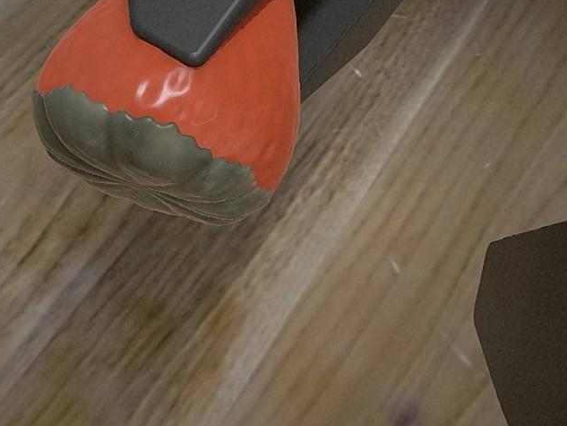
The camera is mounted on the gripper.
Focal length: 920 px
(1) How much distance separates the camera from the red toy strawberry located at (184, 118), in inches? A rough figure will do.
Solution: 5
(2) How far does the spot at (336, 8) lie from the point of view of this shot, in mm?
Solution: 191
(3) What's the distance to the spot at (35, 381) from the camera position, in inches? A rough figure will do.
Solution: 10
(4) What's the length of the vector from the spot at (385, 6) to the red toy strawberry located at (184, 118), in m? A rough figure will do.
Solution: 0.09
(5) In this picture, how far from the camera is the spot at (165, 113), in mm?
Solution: 130
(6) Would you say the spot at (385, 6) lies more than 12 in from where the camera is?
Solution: No.
